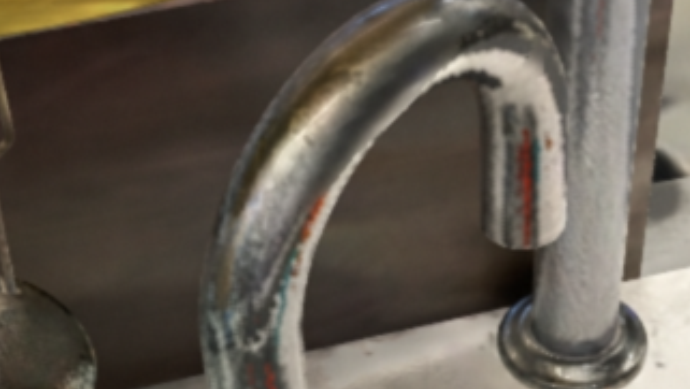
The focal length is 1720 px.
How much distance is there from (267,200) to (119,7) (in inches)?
2.68

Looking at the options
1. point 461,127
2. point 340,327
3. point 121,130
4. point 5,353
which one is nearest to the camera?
point 5,353

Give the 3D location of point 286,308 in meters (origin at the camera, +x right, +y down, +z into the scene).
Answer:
(-0.010, 0.020, 0.301)

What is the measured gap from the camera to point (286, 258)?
0.971 feet

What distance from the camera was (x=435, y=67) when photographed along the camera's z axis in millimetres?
305

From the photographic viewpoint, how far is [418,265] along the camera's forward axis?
503mm

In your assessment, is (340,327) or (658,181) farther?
(658,181)

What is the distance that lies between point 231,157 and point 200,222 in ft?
0.074

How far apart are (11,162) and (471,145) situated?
0.414ft

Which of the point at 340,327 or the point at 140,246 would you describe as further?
the point at 340,327

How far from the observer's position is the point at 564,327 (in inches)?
19.21

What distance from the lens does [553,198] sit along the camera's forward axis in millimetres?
360

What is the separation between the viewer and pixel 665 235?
1376 mm

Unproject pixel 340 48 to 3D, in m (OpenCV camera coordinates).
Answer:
(-0.001, -0.025, 0.298)

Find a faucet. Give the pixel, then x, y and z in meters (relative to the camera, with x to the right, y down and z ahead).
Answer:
(239, 314), at (-0.018, 0.021, 0.299)

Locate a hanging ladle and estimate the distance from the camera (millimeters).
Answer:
[31, 379], 405 millimeters

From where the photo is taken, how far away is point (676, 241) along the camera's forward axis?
136.9 centimetres

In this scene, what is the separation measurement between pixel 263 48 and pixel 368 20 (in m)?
0.141

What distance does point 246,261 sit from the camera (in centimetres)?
29.5
